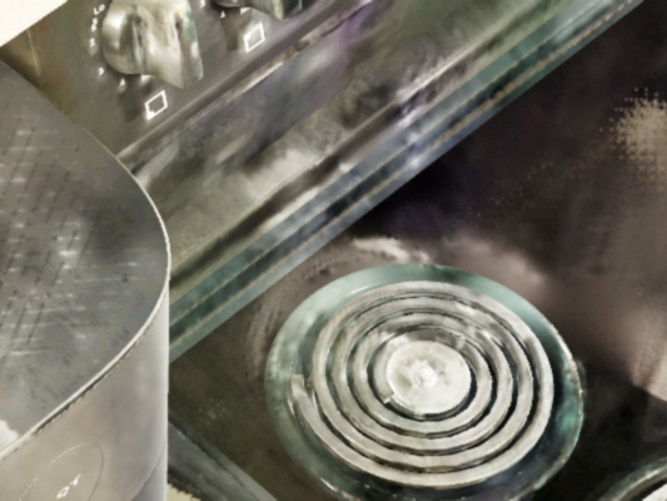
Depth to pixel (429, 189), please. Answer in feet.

~6.2 feet

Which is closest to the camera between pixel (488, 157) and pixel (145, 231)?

pixel (145, 231)

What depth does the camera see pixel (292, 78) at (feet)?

~6.1 feet

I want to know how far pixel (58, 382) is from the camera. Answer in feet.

~4.9 feet

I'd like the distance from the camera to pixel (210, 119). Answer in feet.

~5.9 feet

